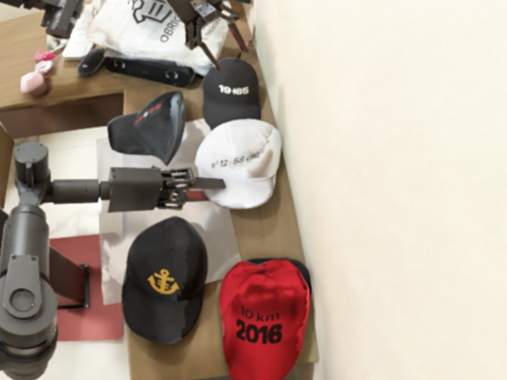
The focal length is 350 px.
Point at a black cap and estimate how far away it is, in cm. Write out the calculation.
Location: (150, 273)
Endpoints: (155, 342), (174, 215)
Apparent size = sqrt((174 - 155)^2 + (342 - 215)^2) = 128 px
True size ≈ 23.8 cm
Depth = focal length * true size / apparent size = 350 * 23.8 / 128 = 65.1 cm
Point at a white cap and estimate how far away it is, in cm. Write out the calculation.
Location: (235, 146)
Endpoints: (197, 155), (275, 170)
Apparent size = sqrt((275 - 197)^2 + (170 - 155)^2) = 79 px
True size ≈ 17.6 cm
Depth = focal length * true size / apparent size = 350 * 17.6 / 79 = 78.0 cm
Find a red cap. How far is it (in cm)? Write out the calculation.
Location: (259, 318)
Endpoints: (222, 323), (306, 323)
Apparent size = 306 - 222 = 84 px
True size ≈ 16.2 cm
Depth = focal length * true size / apparent size = 350 * 16.2 / 84 = 67.5 cm
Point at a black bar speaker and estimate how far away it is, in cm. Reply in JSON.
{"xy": [143, 67], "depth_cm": 85.2}
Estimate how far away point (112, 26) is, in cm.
81.6
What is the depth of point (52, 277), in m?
1.094
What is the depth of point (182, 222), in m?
0.656
